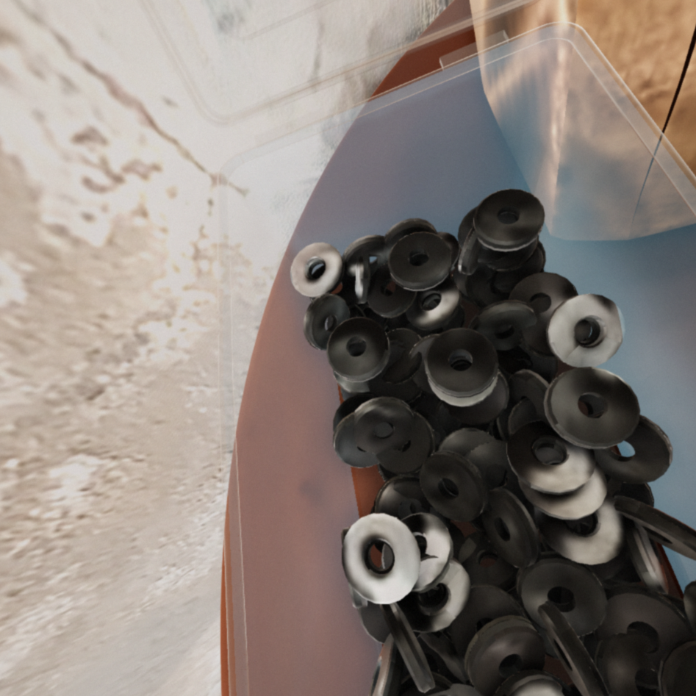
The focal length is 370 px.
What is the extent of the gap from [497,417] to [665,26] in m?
0.081

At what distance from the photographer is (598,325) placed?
8.0 cm

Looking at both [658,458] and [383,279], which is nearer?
[658,458]

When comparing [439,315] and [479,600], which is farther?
[439,315]

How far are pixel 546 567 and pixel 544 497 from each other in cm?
1.4

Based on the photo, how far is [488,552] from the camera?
8.7 cm

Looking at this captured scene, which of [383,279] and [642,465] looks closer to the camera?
[642,465]

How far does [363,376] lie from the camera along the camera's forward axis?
8.7 cm

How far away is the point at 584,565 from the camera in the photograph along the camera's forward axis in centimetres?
7.1

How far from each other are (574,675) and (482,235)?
9.2 centimetres

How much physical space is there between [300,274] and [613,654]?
0.359 ft

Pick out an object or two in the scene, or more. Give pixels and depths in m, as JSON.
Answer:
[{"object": "washer", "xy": [361, 575], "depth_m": 0.073}]

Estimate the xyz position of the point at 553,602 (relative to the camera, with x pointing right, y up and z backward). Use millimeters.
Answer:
(42, -52, -73)

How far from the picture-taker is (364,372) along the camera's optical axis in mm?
87

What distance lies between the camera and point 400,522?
2.93 inches

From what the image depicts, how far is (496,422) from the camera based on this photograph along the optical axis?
0.093 metres

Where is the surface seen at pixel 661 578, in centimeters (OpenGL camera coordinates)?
(5.9, -4.3, -6.7)

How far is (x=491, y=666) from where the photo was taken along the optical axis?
67 millimetres
